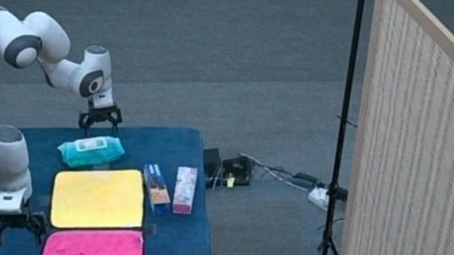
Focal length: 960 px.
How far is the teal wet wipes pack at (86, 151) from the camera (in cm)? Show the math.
Real size ~ 20.4 cm
Opposite edges: (62, 155), (121, 146)
Size in pixels = sqrt((121 - 62)**2 + (155 - 146)**2) = 60 px
Depth = focal length * real size / size in pixels = 960 * 20.4 / 60 = 326.4 cm
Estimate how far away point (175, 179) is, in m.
3.120
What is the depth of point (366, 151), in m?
2.388
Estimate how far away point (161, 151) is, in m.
3.246
